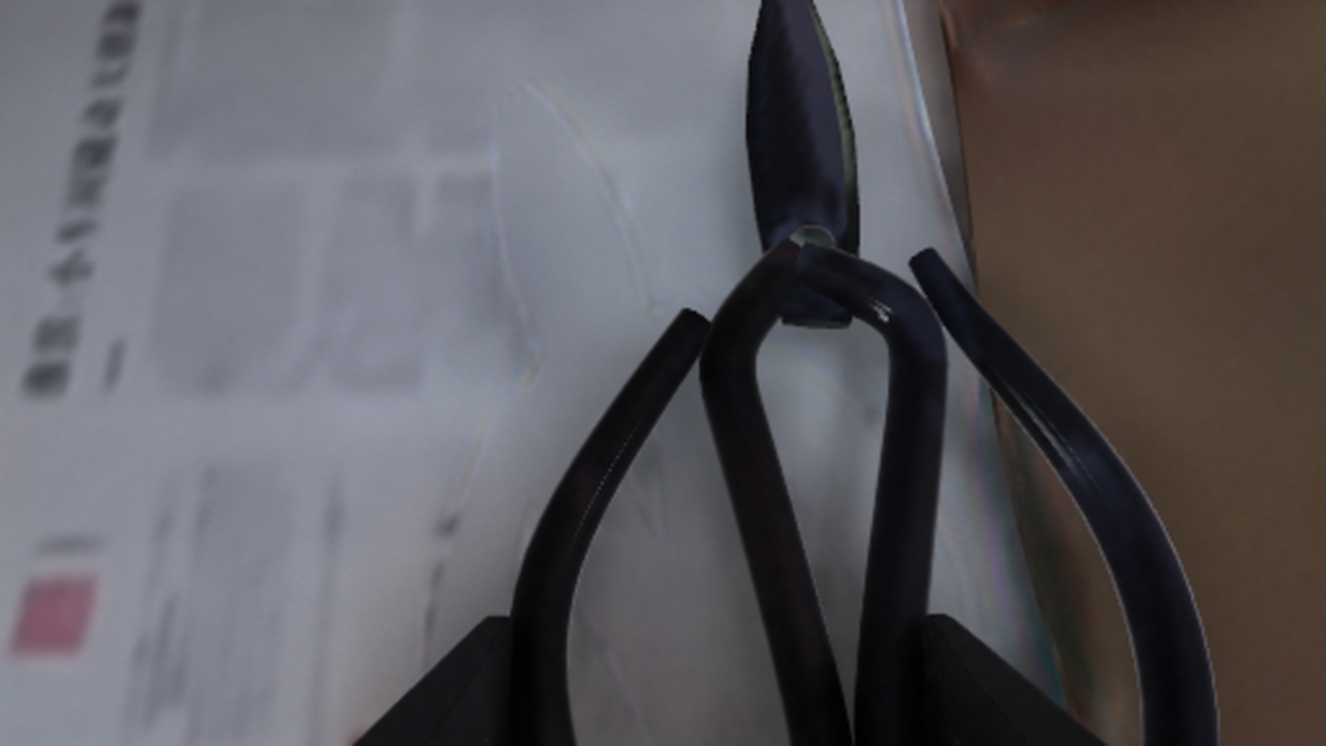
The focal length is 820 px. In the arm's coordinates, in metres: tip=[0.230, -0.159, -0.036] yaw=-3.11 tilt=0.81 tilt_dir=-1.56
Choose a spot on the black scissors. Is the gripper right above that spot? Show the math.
Black scissors: pixel (804, 154)
Spot straight below the gripper: (706, 653)
Gap right in the picture ≈ 0.016 m
Gap up in the picture ≈ 0.077 m
Picture right, in the arm's axes = (cos(yaw), sin(yaw)) = (cos(-3.11), sin(-3.11)) = (-1.000, -0.032)
Picture up, in the arm's axes = (-sin(yaw), cos(yaw)) = (0.032, -1.000)
Move = gap right × picture right + gap up × picture up = 0.016 × (-1.000, -0.032) + 0.077 × (0.032, -1.000) = (-0.014, -0.078) m
New position = tip + move = (0.230, -0.159) + (-0.014, -0.078) = (0.216, -0.237) m
Length of the move = √((-0.014)² + (-0.078)²) = 0.079 m
Lined up (within 0.02 m)? 0.079 ≥ 0.02, so no
